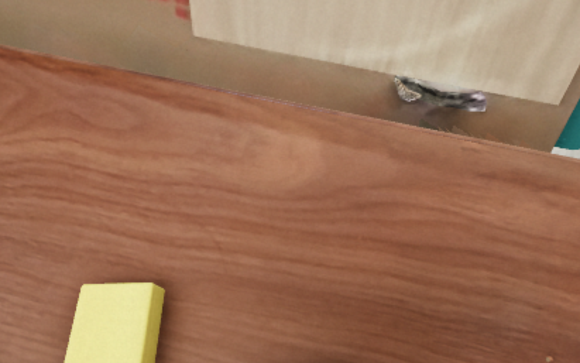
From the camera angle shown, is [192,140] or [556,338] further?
[192,140]

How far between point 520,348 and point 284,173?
12.5cm

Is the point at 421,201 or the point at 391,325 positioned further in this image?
the point at 421,201

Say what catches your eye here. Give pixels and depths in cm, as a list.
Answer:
- yellow rectangular block (124, 322): 16.9 cm

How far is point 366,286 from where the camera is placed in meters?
0.182

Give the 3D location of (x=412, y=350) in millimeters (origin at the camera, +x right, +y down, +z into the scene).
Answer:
(50, 68, 169)

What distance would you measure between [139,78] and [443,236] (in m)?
0.179

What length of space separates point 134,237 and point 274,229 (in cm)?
6.3

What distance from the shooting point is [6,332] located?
7.37 inches

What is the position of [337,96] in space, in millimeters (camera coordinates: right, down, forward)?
(31, -53, 260)

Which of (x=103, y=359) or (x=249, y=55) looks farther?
(x=249, y=55)

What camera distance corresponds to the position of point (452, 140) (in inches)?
8.14

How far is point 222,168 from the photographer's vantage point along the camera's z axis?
0.211 metres

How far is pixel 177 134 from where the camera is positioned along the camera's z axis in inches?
8.70

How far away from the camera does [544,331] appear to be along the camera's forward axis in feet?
0.550

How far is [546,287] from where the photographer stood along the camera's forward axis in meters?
0.174

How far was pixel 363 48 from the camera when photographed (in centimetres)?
23.4

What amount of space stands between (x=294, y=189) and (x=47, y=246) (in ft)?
0.373
